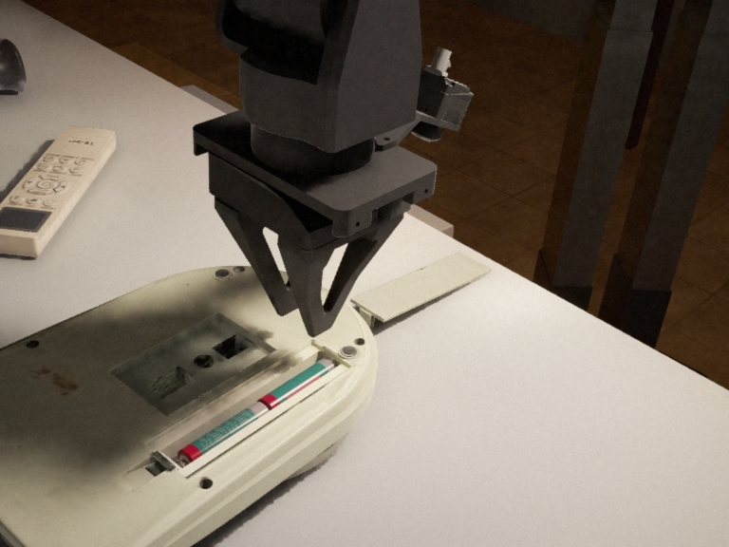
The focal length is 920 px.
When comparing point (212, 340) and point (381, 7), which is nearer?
point (381, 7)

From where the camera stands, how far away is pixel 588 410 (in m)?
0.518

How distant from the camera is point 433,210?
2398mm

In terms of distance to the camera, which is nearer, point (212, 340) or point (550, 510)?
point (550, 510)

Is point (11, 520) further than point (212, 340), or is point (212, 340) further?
point (212, 340)

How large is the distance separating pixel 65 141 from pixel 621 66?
0.543 meters

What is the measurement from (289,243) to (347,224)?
0.117 feet

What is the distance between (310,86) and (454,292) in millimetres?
267

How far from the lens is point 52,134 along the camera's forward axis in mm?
759

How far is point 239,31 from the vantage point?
398mm

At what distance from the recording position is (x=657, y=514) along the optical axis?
45.7cm

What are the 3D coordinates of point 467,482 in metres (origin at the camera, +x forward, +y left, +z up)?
(0.466, -0.052, -0.106)

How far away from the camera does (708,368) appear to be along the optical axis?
1.919 m

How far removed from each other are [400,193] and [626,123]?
62.3cm

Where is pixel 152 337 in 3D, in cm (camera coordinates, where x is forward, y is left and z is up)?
(48.8, 11.3, -3.4)

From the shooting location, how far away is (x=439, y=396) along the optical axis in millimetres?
520

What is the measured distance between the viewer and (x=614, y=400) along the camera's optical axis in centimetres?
52.7
